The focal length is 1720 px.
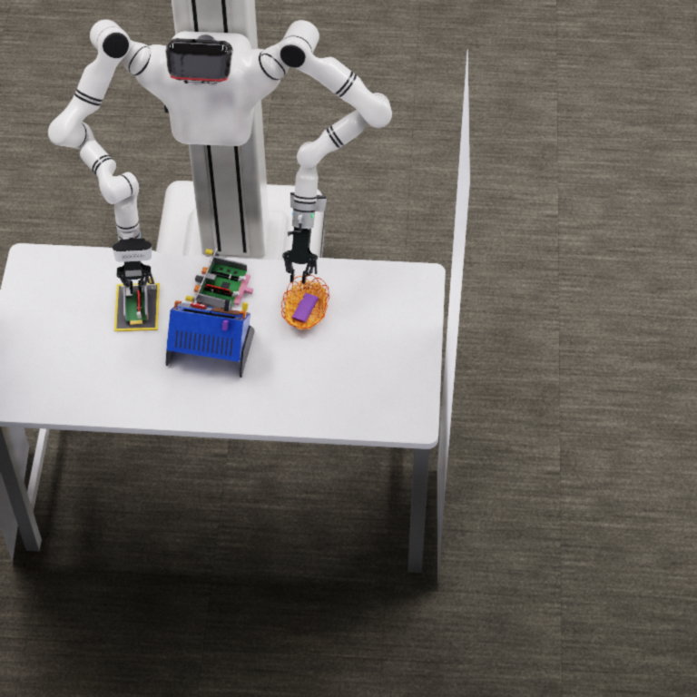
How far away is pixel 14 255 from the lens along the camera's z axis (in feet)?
15.396

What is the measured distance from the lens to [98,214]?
18.828 feet

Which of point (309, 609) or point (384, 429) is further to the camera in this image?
point (309, 609)

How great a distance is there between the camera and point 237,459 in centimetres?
517.9

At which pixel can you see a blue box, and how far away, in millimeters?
[186,328], 4406 millimeters

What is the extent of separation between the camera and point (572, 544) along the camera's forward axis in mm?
5006

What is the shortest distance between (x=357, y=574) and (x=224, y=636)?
0.420 metres

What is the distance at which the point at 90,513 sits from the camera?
507.4cm

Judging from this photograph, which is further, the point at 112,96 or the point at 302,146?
the point at 112,96

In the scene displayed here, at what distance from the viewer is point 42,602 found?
4905 millimetres

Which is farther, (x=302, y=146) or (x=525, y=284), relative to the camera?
(x=525, y=284)

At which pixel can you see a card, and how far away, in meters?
[229,276], 4.631 meters

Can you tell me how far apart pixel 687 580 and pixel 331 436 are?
125.3cm

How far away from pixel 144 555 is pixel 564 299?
5.201 feet

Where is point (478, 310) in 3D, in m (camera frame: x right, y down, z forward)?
(0.416, -0.120, 5.499)

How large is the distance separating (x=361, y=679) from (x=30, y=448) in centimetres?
125.1

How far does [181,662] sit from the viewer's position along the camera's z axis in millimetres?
4794

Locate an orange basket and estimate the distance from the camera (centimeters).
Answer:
[290, 303], 457.8 centimeters

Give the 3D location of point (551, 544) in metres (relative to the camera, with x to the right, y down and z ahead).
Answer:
(0.589, 0.571, 5.005)

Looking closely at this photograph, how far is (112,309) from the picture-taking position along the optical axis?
4585 mm
